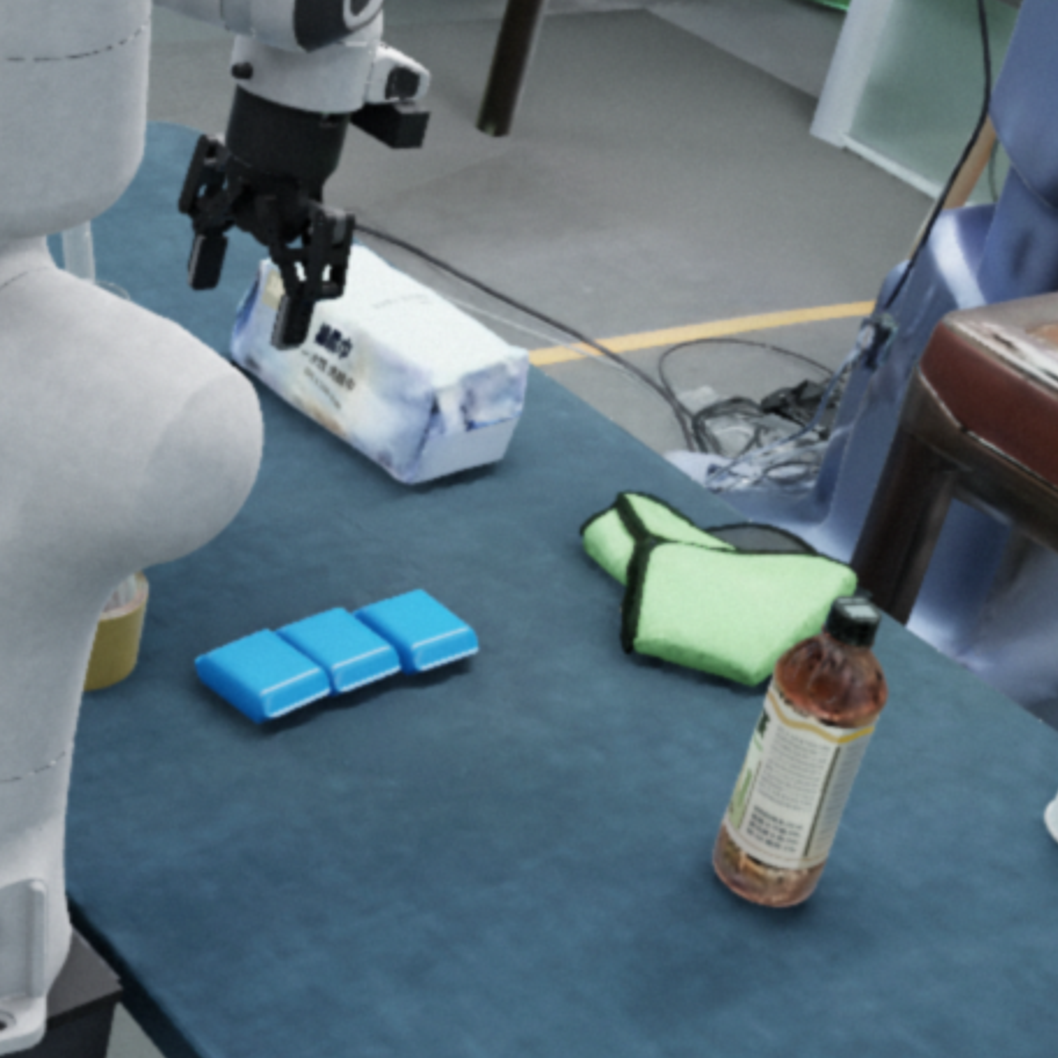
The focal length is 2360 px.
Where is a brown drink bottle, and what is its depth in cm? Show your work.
Location: (806, 799)
Endpoints: (748, 749), (851, 784)
Size in the image = sqrt((851 - 748)^2 + (784 - 749)^2) = 109 px
Actual size: about 6.3 cm
Depth = focal length * actual size / size in the image = 2360 * 6.3 / 109 = 136.4 cm
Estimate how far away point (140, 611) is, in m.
1.472
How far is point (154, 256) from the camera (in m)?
2.062
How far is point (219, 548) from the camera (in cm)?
165.0
